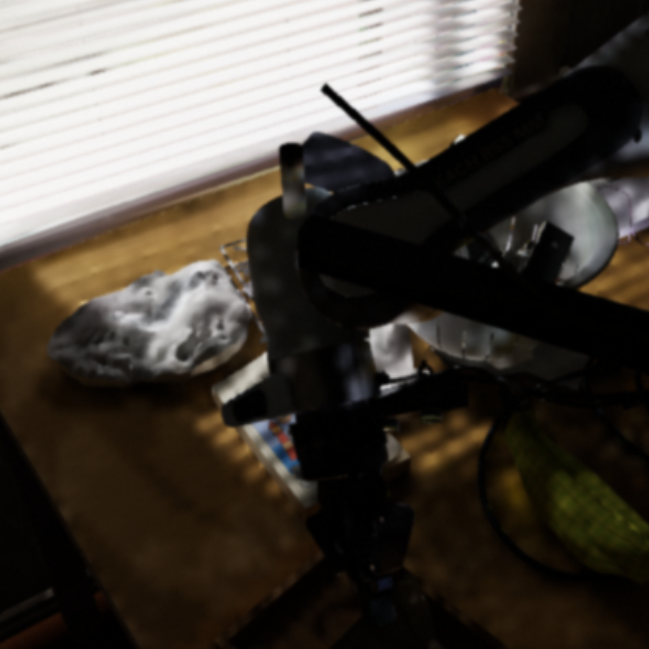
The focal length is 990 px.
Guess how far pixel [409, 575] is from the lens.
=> Approx. 83.1 centimetres
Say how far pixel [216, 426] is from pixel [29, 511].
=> Approx. 52.1 centimetres
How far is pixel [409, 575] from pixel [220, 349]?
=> Approx. 37.3 centimetres
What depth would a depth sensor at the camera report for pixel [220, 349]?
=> Approx. 109.5 centimetres
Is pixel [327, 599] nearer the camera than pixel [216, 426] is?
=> Yes
